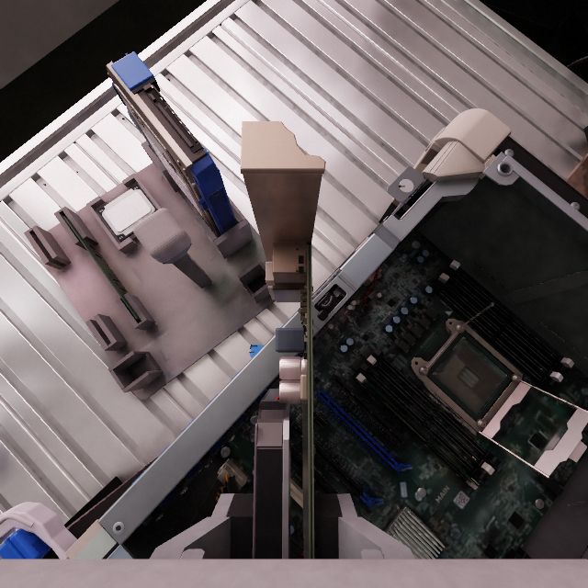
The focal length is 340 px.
Query: left or right for the hard drive at [145, 109]
Result: Left
Query: What two moves in the plane at right angles to the fingers would put the TCP in line with the cpu at [119, 216]?
Result: 0.187 metres left, then 0.182 metres up
Query: How far forward along the gripper's pointing direction does the cpu at [119, 216] sit relative to the gripper's fingertips?
Result: 0.228 metres
Query: What forward advance puts the fingertips level with the hard drive at [145, 109]?
Result: 0.095 metres
